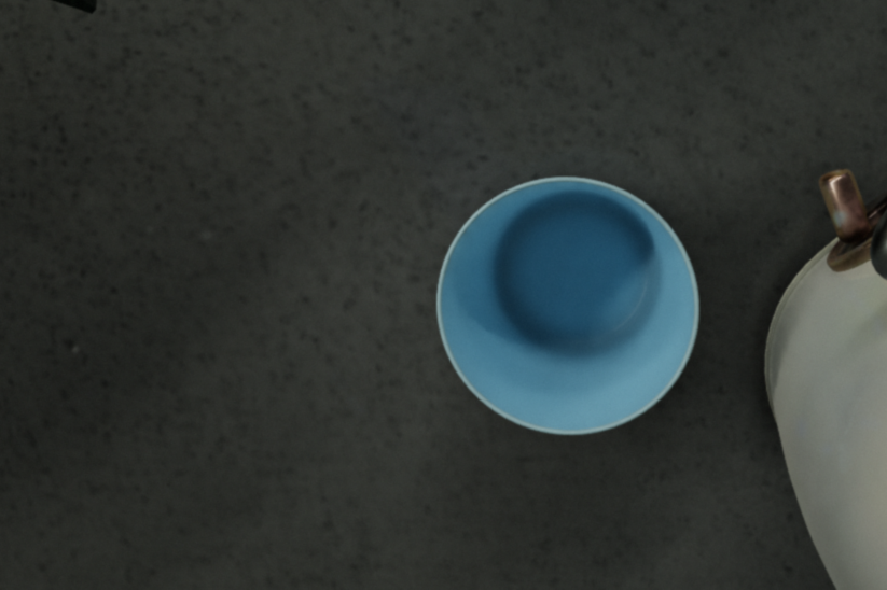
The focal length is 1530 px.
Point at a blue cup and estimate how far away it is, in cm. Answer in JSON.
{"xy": [540, 309], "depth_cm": 54.4}
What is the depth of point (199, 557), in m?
0.578
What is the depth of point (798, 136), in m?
0.528
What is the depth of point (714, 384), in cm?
53.8
